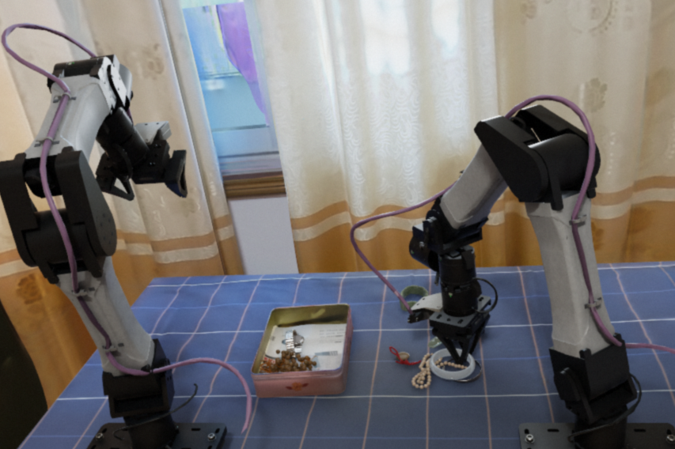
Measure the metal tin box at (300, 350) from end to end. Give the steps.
Physical size ≈ 16.4 cm
Edge pixels: (256, 352), (350, 348)
Size in the image = √((350 − 256)² + (352 − 348)²) = 94 px
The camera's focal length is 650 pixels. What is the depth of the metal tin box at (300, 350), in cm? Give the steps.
Depth = focal length × physical size / size in the image = 650 × 16.4 / 94 = 113.4 cm
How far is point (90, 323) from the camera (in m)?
0.81
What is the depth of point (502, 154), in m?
0.76
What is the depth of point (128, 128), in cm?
94.4
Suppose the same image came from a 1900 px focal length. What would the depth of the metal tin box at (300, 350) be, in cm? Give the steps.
Depth = focal length × physical size / size in the image = 1900 × 16.4 / 94 = 331.5 cm
